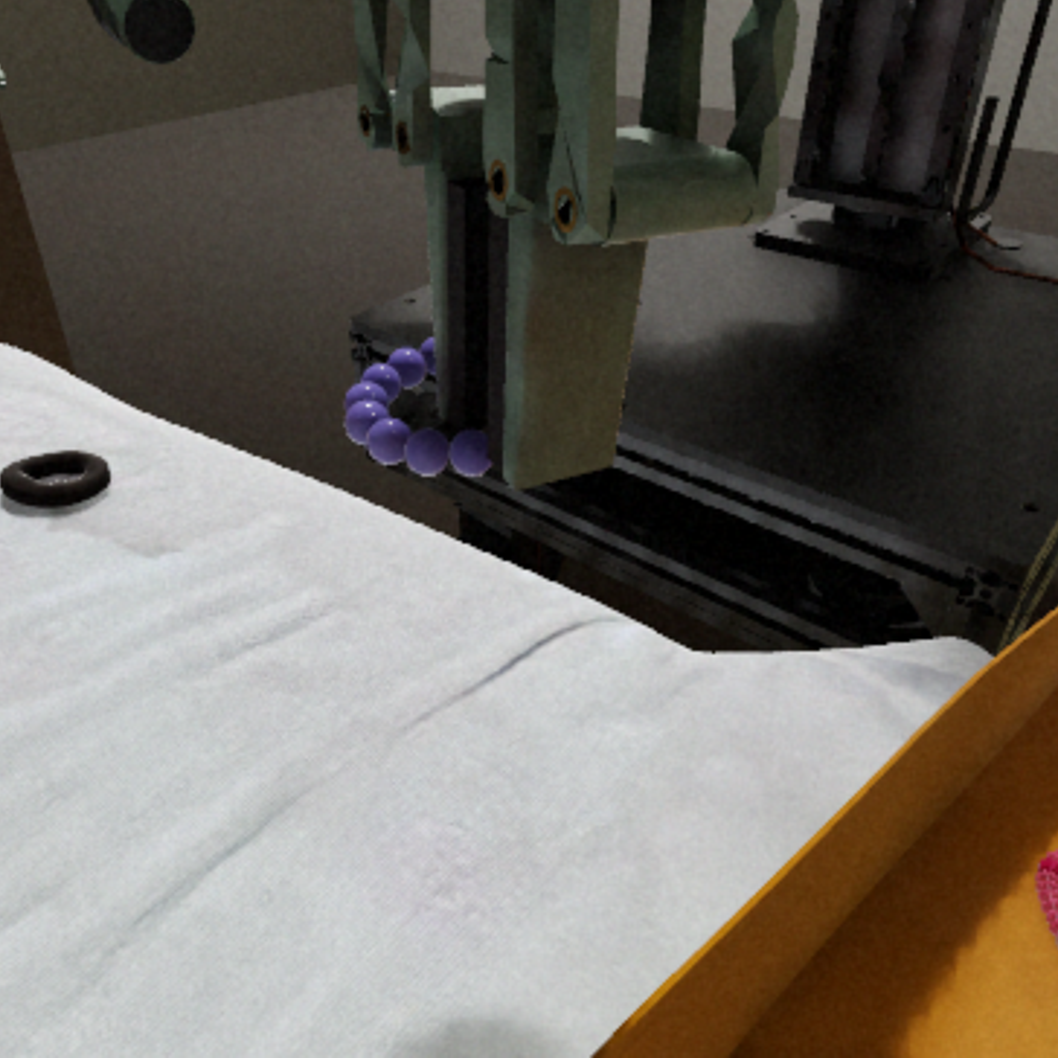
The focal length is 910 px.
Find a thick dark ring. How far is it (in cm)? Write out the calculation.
Position in the image: (21, 481)
Edges: (0, 479), (109, 479)
Size in pixels = 109 − 0 = 109 px
Actual size ≈ 4.8 cm
Distance = focal length × actual size / size in pixels = 910 × 4.8 / 109 = 40.1 cm
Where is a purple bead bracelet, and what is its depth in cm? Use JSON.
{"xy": [431, 457], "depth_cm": 18.2}
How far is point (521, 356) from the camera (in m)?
0.154
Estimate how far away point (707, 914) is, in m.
0.247
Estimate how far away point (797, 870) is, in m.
0.193
